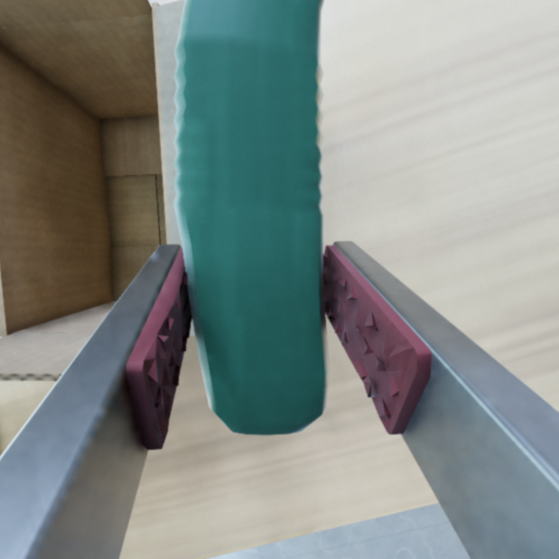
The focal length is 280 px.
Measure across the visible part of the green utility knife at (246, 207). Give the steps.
True size ≈ 3.0 cm
Opposite edges: (174, 207), (321, 208)
Size in the image = √((321 - 174)² + (208 - 207)²) = 147 px
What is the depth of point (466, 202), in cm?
22.8
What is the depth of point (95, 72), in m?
0.176
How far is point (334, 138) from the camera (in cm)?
23.1
